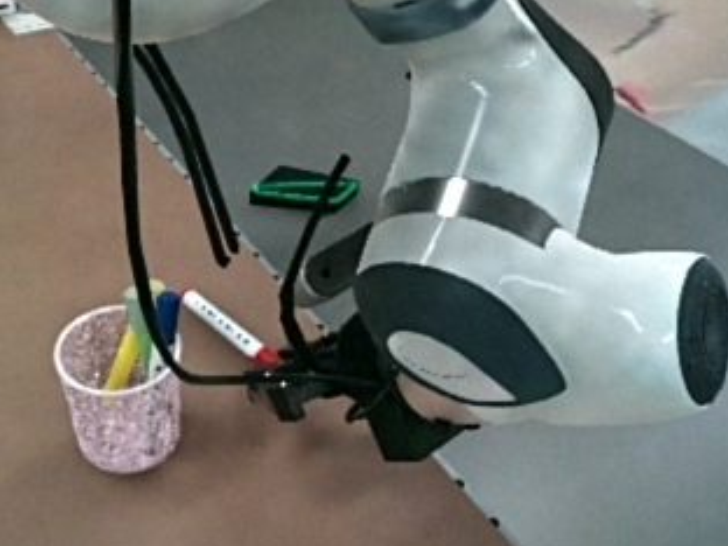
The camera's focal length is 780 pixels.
Q1. Is the spot at pixel x=544, y=225 or the pink pen holder near x=110, y=444 the nearer one?
A1. the spot at pixel x=544, y=225

Q2. Camera distance of the spot at pixel x=239, y=169?
A2. ~219 centimeters

Q3. Compute the depth of the spot at pixel x=304, y=131 in camera coordinates.
A3. ~238 centimeters

Q4. How much is the distance from the pink pen holder near x=110, y=444 to the spot at pixel x=327, y=470?
A4. ~17 centimeters

Q5. Does the camera see the spot at pixel x=638, y=278 at a greater distance than the spot at pixel x=330, y=220? Yes or no?
A5. no

Q6. Estimate the distance that separates the spot at pixel x=638, y=278 and the spot at pixel x=304, y=131.
A6. ~209 centimeters

Q7. is the spot at pixel x=327, y=470 closer than 140 centimeters to the camera
Yes or no?
A7. yes

Q8. does the spot at pixel x=400, y=134 sit further than 600 centimeters away from the lens
Yes or no?
A8. no

